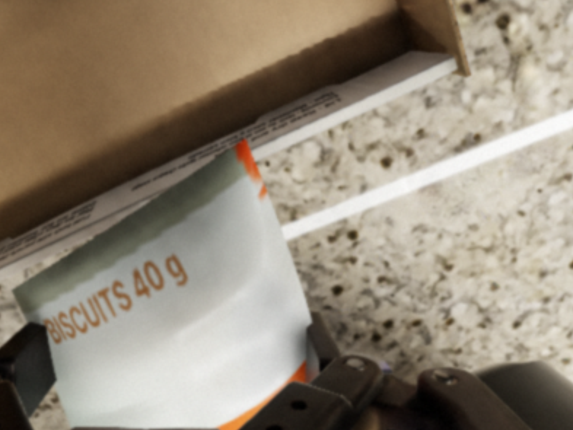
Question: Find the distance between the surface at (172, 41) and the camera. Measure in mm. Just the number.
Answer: 202

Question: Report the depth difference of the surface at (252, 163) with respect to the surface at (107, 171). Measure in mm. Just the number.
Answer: -106

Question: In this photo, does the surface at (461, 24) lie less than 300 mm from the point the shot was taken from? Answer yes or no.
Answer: Yes

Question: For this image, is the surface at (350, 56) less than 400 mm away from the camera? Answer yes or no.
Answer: Yes

